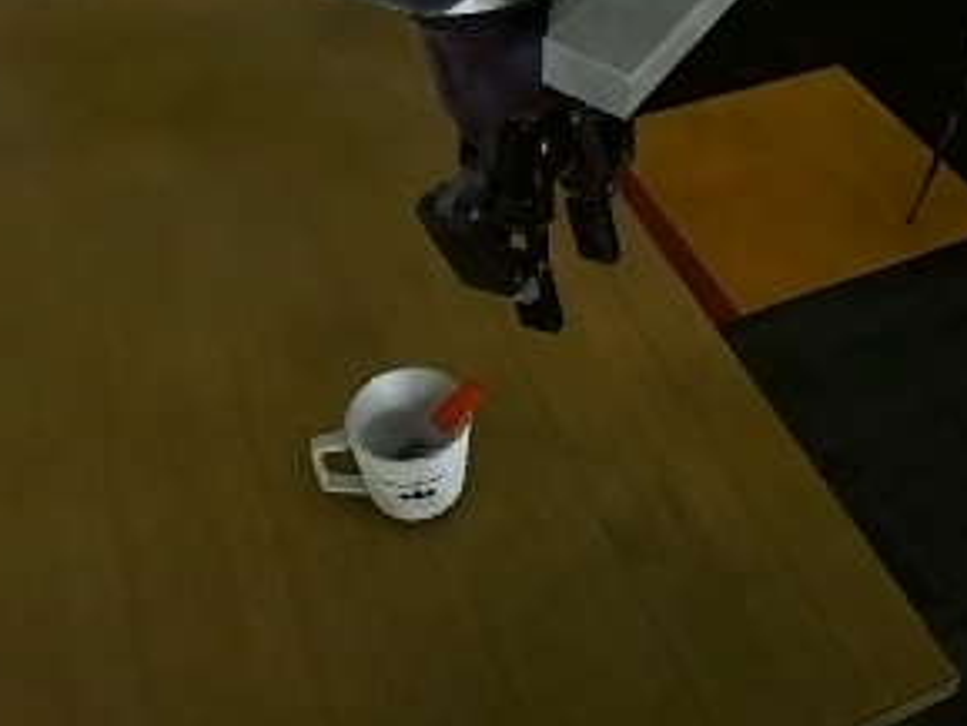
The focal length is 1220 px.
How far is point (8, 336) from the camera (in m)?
1.10
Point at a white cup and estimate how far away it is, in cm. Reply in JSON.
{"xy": [369, 409], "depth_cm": 96.0}
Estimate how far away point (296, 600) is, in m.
0.91
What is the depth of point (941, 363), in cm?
212.1
